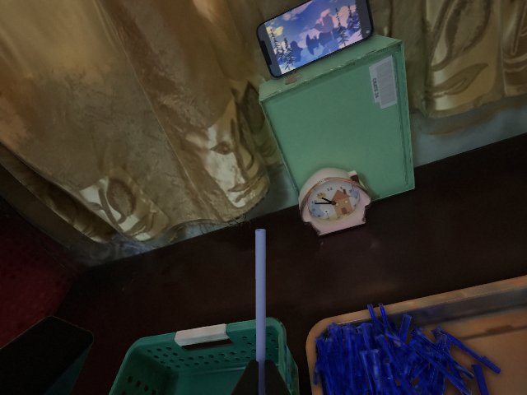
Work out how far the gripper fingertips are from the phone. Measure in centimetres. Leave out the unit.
43.8
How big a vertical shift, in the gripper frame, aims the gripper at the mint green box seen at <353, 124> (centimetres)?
up by 12.8
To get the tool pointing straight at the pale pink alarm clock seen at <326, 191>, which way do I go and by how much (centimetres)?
right by 10.2; up by 2.5
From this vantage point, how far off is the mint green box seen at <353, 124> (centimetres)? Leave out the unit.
39.7
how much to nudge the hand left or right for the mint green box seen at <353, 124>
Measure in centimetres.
right by 13.9
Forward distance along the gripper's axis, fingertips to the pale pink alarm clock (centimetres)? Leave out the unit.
33.2
